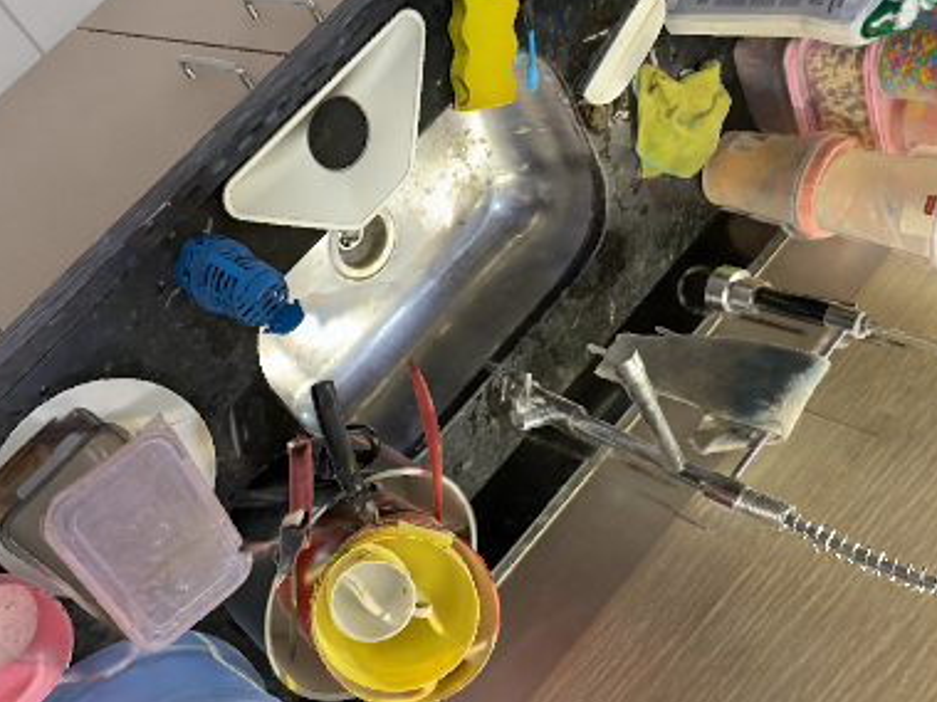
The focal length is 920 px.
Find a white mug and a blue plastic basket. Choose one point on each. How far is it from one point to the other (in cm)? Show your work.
White mug: pixel (377, 604), depth ≈ 92.7 cm
Blue plastic basket: pixel (238, 287), depth ≈ 73.1 cm
Gap across the image ≈ 31.3 cm
Depth gap = 92.7 - 73.1 = 19.6 cm
Total distance = √(gap across the image² + depth gap²) = √(31.3² + 19.6²) = 36.9 cm
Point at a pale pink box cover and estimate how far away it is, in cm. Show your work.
Location: (171, 559)
Opposite edges: (87, 590), (212, 490)
Span in the image = √((212 - 87)² + (590 - 490)²) = 160 px
Physical span ≈ 12.8 cm
Depth = focal length · physical span / span in the image = 920 · 12.8 / 160 = 73.6 cm
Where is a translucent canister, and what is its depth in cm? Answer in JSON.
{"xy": [881, 213], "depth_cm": 101.5}
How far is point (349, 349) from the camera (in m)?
1.166
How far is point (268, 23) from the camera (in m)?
1.031
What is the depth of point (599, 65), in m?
1.003
